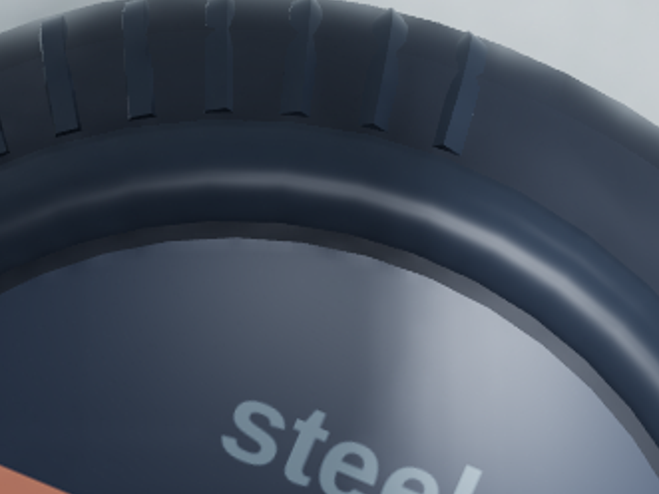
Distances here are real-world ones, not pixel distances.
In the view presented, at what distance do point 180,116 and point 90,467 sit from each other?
0.048 feet

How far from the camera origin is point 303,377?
0.05 metres

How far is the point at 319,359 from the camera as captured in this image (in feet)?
0.17

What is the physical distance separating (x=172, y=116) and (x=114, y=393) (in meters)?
0.01

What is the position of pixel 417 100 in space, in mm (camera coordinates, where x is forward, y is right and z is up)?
(53, 4, 6)

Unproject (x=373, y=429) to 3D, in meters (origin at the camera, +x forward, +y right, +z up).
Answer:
(0.051, 0.002, -0.007)

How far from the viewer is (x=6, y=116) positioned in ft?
0.17

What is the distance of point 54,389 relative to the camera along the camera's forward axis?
1.99 inches

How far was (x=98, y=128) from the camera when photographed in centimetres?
5.1

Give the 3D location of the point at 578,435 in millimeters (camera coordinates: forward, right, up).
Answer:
(51, 10, -8)

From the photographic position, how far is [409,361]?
0.168 feet

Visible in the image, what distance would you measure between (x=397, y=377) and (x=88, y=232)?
0.01 m

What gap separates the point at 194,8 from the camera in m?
0.06

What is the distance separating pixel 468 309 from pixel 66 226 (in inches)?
0.65

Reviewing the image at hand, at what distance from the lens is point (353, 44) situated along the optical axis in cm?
5.4

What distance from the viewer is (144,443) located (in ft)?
0.17
